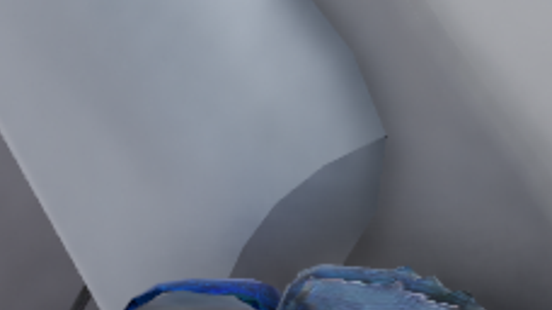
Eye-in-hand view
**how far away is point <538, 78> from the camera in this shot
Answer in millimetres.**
70 millimetres

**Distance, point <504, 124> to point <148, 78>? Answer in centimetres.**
2.5 centimetres

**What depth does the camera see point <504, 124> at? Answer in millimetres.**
69 millimetres

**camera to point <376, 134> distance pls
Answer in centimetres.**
7.7 centimetres

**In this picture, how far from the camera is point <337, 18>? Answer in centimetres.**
7.8 centimetres

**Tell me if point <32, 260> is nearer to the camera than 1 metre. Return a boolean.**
False

